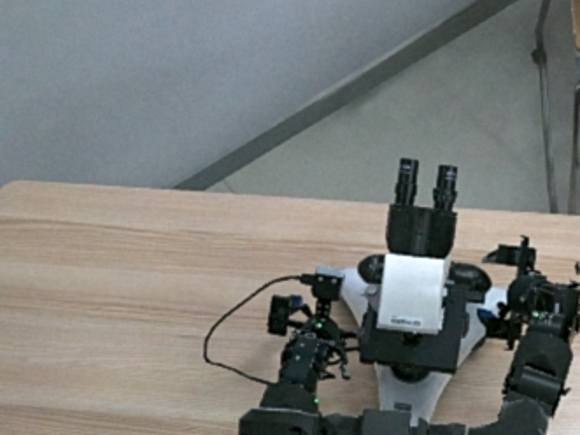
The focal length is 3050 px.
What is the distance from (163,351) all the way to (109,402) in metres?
0.116

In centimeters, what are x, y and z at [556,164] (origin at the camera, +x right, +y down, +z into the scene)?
(48.9, -9.8, 559.5)

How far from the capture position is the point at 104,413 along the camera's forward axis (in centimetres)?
453.7

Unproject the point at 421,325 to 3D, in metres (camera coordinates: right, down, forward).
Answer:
(0.183, 0.150, 4.254)

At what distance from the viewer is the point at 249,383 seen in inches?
179.35

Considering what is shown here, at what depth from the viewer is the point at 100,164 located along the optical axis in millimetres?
5324

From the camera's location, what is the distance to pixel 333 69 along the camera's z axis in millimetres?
5579

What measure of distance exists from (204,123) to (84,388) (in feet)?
3.234

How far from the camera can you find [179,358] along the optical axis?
15.031ft

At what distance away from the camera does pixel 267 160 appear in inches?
221.17

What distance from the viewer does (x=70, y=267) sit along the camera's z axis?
467.1cm

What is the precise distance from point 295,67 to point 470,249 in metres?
0.923

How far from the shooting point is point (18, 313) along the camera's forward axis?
463.2cm

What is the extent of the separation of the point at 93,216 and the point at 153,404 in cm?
34.4

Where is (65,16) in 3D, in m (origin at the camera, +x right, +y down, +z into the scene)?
(-0.360, -0.322, 4.929)

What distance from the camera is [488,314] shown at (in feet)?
14.641

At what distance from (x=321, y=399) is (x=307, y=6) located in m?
1.043
